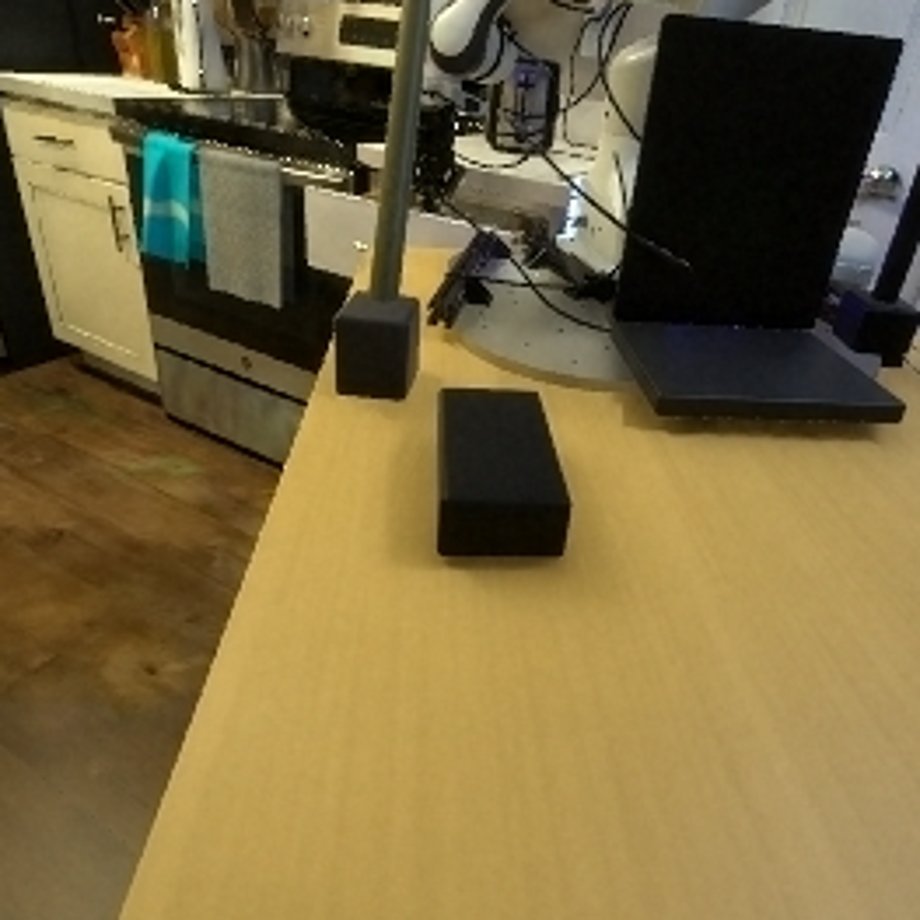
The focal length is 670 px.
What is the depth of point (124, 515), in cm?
166.7
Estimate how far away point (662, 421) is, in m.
0.56
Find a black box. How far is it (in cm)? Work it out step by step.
Position in the image: (505, 477)
Opposite edges: (438, 472), (563, 472)
Size in the image = 563 - 438 = 125 px
True size ≈ 7.4 cm
Depth = focal length * true size / size in the image = 670 * 7.4 / 125 = 39.7 cm
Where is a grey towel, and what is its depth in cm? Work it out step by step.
Position in the image: (264, 246)
Opposite edges: (246, 158), (246, 299)
Size in the image = 299 - 158 = 141 px
True size ≈ 31.8 cm
Depth = focal length * true size / size in the image = 670 * 31.8 / 141 = 151.1 cm
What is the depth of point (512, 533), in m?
0.38
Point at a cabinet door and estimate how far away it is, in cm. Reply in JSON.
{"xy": [110, 278], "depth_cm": 196.0}
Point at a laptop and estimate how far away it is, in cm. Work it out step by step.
Position in the image: (753, 117)
Opposite edges: (755, 419), (769, 25)
Size in the image = sqrt((769 - 755)^2 + (419 - 25)^2) = 394 px
True size ≈ 33.2 cm
Depth = focal length * true size / size in the image = 670 * 33.2 / 394 = 56.5 cm
